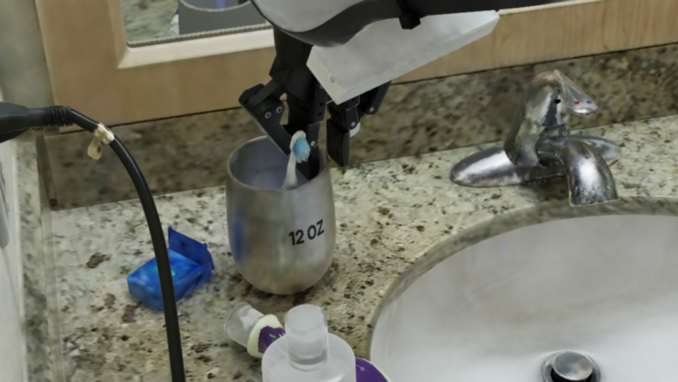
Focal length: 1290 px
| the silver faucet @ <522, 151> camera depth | 1145 millimeters |
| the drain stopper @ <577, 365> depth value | 1170 millimeters |
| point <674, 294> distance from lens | 1193 millimeters |
